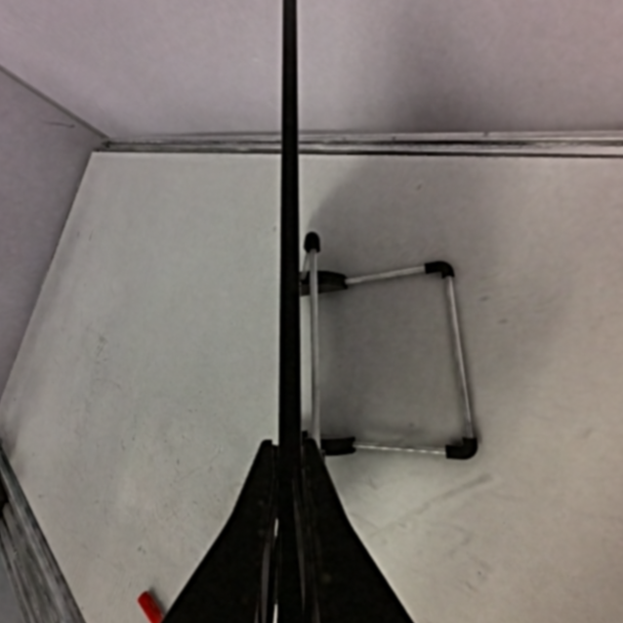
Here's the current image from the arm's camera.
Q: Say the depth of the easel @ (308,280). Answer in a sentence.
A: Along the camera's viewing axis, the easel @ (308,280) is 0.298 metres out.
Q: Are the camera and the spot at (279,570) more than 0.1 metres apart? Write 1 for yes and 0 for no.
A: 0
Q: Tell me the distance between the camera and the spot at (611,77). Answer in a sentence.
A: In camera coordinates, the spot at (611,77) has a depth of 0.230 metres.
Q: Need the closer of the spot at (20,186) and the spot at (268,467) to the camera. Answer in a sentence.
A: Between the spot at (20,186) and the spot at (268,467), the lens is nearest to the spot at (268,467).
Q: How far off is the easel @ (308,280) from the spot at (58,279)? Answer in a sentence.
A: Measured in 3D, the distance from the spot at (58,279) to the easel @ (308,280) is 0.675 metres.
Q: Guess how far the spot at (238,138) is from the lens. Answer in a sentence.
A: In camera coordinates, the spot at (238,138) has a depth of 0.472 metres.
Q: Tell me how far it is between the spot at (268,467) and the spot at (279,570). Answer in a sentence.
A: The real-world distance between the spot at (268,467) and the spot at (279,570) is approximately 0.022 metres.
